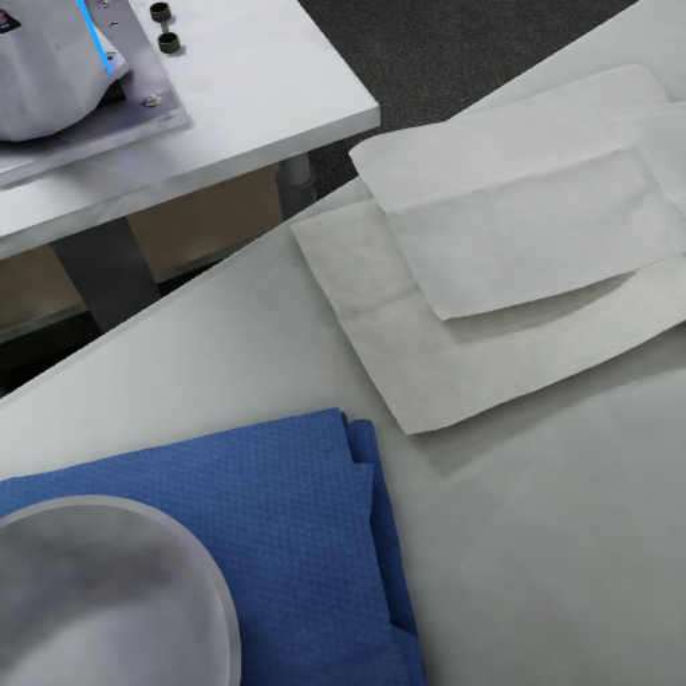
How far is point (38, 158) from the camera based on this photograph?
2.263 ft

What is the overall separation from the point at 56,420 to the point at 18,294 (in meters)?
0.639

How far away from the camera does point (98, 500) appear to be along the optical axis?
29.0cm

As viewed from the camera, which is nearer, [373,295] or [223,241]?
[373,295]

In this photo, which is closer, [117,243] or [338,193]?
[338,193]

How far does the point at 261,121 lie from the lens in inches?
28.34

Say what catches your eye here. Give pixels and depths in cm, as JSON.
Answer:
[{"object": "paper towel", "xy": [571, 174], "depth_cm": 42.1}, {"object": "black dust caps", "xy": [165, 46], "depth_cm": 78.6}]

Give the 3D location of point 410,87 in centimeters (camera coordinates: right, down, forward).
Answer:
(17.4, -65.5, 190.5)

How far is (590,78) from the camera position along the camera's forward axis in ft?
1.553

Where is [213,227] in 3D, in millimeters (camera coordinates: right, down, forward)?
(-173, -155, 991)

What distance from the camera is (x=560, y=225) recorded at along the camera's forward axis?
0.400 m

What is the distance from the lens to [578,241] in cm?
39.4

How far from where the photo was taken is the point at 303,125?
2.337 feet

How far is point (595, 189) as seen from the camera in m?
0.414

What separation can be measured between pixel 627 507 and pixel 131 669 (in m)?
0.212

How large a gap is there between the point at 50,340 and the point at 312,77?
551 millimetres

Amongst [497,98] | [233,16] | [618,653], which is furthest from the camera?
[233,16]

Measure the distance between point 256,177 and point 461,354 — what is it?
659 mm
